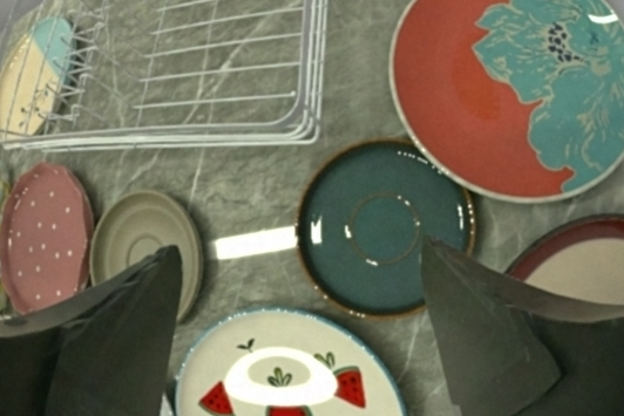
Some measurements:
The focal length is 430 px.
1. In image terms, is the red turquoise plate located at (541, 75) left of the end effector?
no
2. With respect to the TCP, which is closer, the pink plate located at (58, 206) or the spot at pixel (266, 229)?
My pick is the spot at pixel (266, 229).
3. Tell me the sideways offset of the spot at pixel (399, 372) relative to the end effector. A rough figure will do.
Close to 7 centimeters right.
4. How far am I from the spot at pixel (306, 249), measured at the fingertips? A rough figure will do.
21 centimeters away.
5. Advance the TCP 30 centimeters along its approach direction: would it remain short of the red turquoise plate located at (541, 75)?
no
